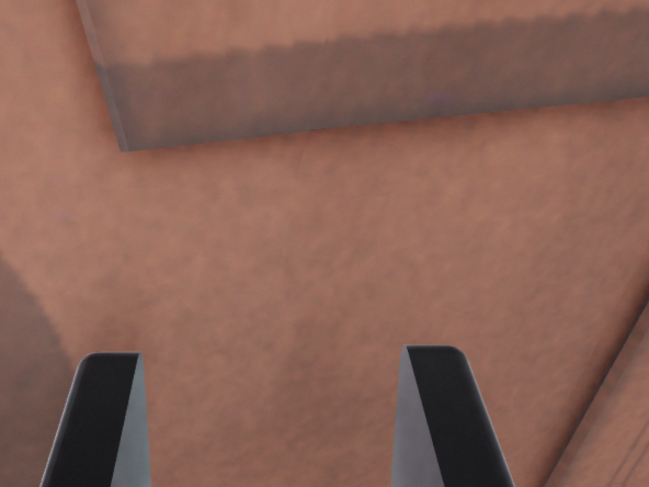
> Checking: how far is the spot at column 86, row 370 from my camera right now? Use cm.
Roughly 9.3 cm
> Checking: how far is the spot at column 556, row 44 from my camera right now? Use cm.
Roughly 13.6 cm
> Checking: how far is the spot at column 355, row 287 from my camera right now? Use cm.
Roughly 16.1 cm
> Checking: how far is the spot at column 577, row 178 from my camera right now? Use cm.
Roughly 16.0 cm
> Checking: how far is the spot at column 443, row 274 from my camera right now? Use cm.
Roughly 16.5 cm
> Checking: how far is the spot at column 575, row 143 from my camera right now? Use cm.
Roughly 15.5 cm
